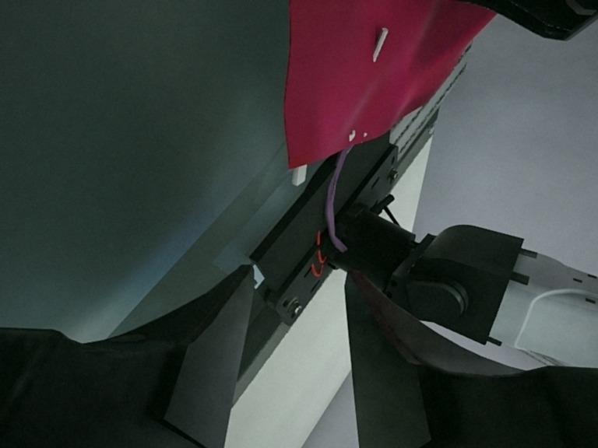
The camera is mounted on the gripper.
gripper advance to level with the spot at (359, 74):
0.134 m
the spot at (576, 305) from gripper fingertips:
0.197 m
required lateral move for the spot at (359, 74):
right
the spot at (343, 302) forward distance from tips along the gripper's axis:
0.185 m
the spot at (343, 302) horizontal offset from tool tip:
0.059 m right
